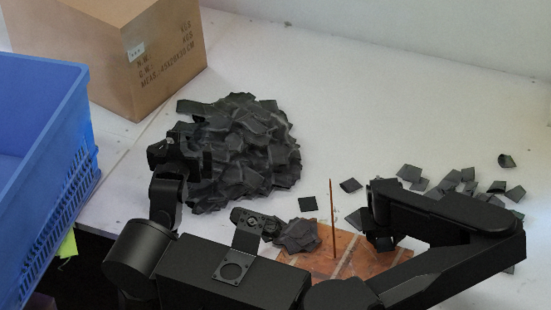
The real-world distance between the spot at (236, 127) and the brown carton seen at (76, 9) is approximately 0.48 meters.
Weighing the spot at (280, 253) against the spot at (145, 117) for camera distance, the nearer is the spot at (280, 253).
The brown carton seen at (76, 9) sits 2.74 meters from the camera.
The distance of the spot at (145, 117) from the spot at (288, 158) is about 0.44 meters.
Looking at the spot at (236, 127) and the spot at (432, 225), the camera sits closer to the spot at (432, 225).
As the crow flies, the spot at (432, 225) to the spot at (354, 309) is 0.30 meters.
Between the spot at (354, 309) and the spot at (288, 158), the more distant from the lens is the spot at (288, 158).
